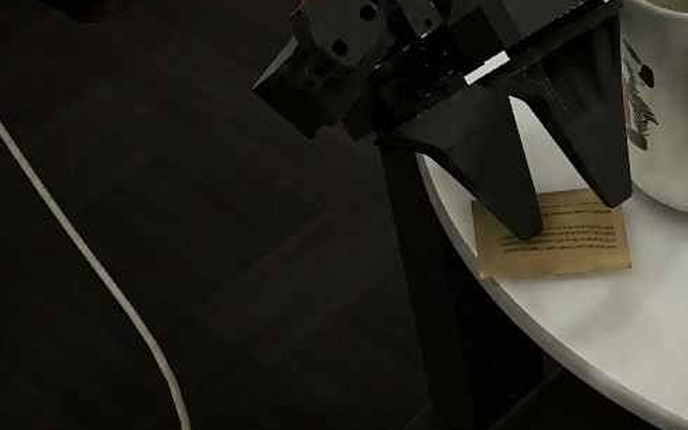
Say whether the point at (530, 426) sits closer to the lens than the point at (61, 108) does. Yes
Which has more distance from the camera: the point at (637, 115) or the point at (253, 359)? point at (253, 359)
What is the depth value of the point at (279, 238)? (Unit: m) 1.97
Guess how far the point at (38, 180) is from the lens. (Unit: m) 2.00
Say the depth of the point at (235, 102). (Unit: m) 2.14
